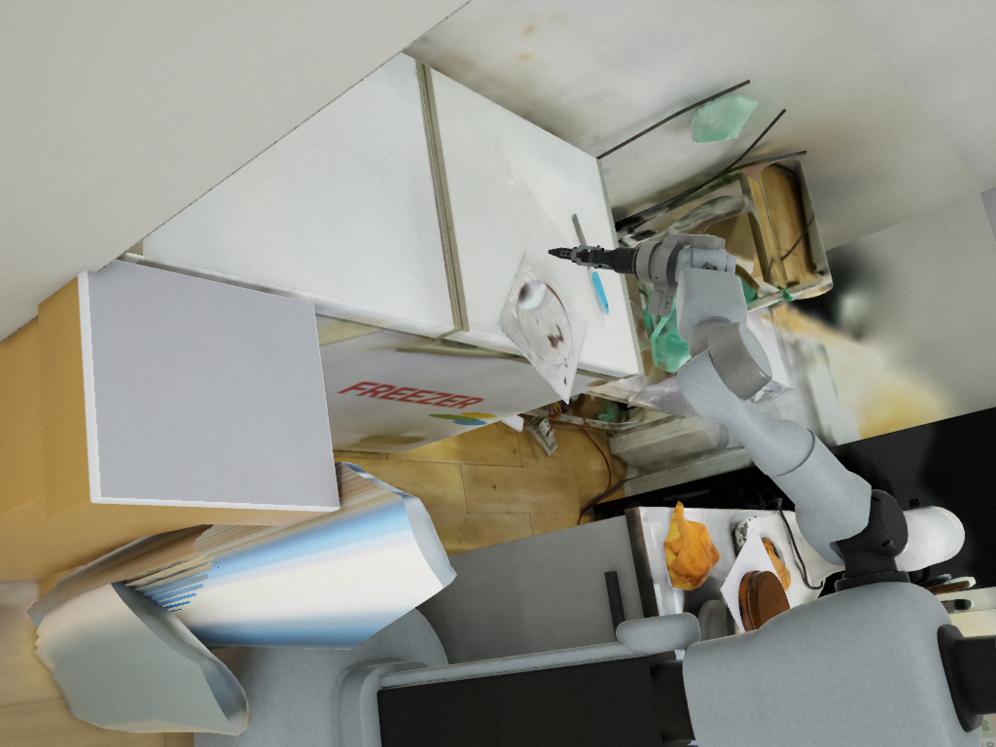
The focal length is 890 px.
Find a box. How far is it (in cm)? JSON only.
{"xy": [142, 377], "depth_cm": 99.8}
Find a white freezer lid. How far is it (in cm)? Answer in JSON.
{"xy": [515, 178], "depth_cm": 177.1}
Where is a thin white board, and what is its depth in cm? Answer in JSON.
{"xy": [748, 557], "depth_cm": 188.2}
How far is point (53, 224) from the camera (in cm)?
88.0
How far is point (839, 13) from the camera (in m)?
1.764
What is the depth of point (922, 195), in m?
2.654
